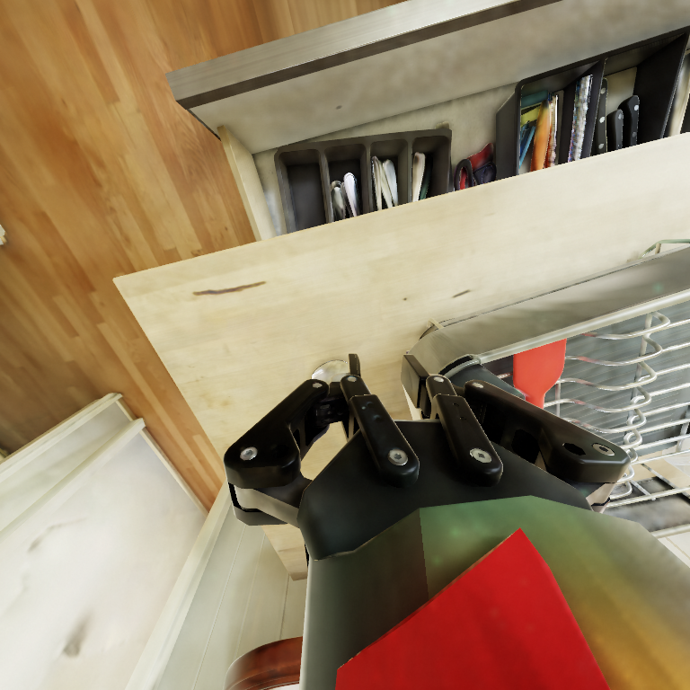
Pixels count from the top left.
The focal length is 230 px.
Query: what is distance of the surface at (397, 129) to the camera
Result: Around 36.2 centimeters
Query: what is distance of the dish rack at (556, 314) to the camera
Result: Around 18.2 centimeters
Query: what is distance of the knife at (617, 137) to the camera
Result: Around 35.4 centimeters
Query: what is distance of the surface at (364, 187) to the camera
Result: Around 37.1 centimeters
Query: what is distance of the surface at (301, 92) to the camera
Result: Around 25.5 centimeters
Query: what is distance of the surface at (314, 398) to the camera
Result: Around 10.8 centimeters
Query: Give the 3D distance separating the surface at (379, 66) and the dish rack at (556, 314).
Result: Around 30.5 centimeters
